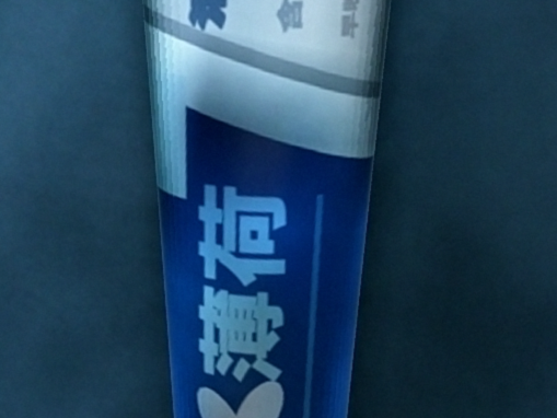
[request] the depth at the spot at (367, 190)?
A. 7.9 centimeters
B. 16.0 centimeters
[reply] B
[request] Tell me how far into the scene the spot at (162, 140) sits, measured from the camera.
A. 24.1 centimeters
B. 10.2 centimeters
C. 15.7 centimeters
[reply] C
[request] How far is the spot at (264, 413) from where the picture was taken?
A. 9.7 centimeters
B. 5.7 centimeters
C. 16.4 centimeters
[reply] C
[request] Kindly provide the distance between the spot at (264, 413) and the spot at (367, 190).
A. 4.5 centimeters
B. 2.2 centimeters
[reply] A
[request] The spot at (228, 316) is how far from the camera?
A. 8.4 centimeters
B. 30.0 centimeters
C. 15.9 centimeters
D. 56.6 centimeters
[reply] C
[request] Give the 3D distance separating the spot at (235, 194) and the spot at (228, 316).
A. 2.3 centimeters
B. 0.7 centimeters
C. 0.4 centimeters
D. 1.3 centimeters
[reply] A
